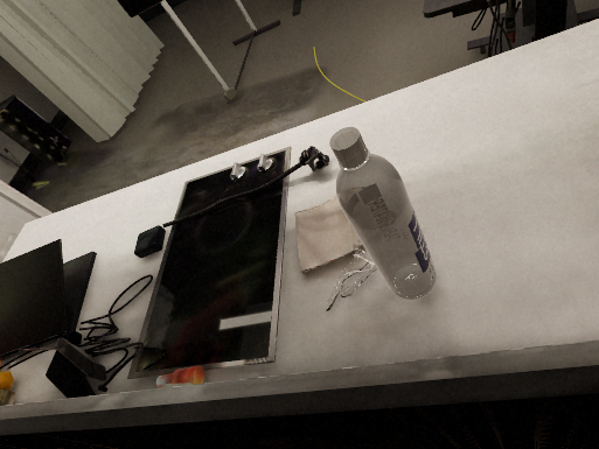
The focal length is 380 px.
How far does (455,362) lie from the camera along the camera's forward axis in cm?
38.5

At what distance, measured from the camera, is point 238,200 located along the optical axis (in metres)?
0.857

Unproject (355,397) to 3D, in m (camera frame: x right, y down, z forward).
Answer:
(0.067, 0.204, 0.450)

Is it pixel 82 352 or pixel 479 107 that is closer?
pixel 479 107

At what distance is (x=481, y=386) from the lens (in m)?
0.397

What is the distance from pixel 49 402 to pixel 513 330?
2.263 ft

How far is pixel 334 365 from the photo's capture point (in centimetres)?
54.5

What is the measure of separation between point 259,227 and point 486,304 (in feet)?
1.438

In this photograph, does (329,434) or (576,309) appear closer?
(576,309)

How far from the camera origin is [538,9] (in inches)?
38.33

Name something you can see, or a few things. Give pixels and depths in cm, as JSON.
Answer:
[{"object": "laptop", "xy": [56, 292], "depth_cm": 87.3}, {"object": "clear water bottle", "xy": [384, 200], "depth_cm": 38.2}, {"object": "power brick", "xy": [67, 369], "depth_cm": 75.7}]

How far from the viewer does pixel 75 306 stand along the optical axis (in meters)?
0.884

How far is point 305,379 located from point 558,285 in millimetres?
338

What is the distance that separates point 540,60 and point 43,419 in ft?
3.490

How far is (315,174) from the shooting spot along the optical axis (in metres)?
0.800

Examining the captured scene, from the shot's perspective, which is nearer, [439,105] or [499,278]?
[499,278]

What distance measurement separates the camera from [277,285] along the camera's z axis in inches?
26.40

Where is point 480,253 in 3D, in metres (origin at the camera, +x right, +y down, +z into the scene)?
(0.261, 0.042, 0.543)
